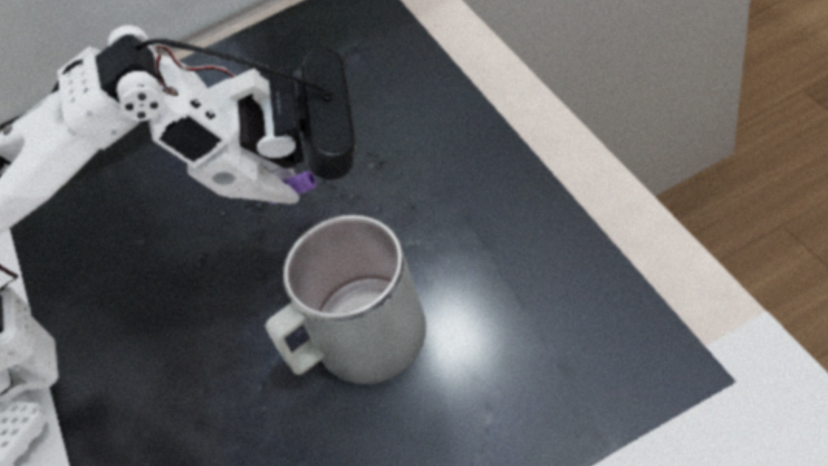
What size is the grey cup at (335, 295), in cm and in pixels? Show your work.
Actual size ≈ 12.5 cm
Opposite edges: (312, 226), (366, 383)
Size in the image = sqrt((366 - 312)^2 + (383 - 226)^2) = 166 px
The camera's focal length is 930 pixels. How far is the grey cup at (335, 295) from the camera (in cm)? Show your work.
Depth = focal length * actual size / size in the image = 930 * 12.5 / 166 = 70.0 cm
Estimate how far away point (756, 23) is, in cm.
187.3
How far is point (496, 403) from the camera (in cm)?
67.4
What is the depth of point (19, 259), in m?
0.874
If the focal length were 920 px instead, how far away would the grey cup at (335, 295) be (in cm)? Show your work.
Depth = focal length * actual size / size in the image = 920 * 12.5 / 166 = 69.3 cm
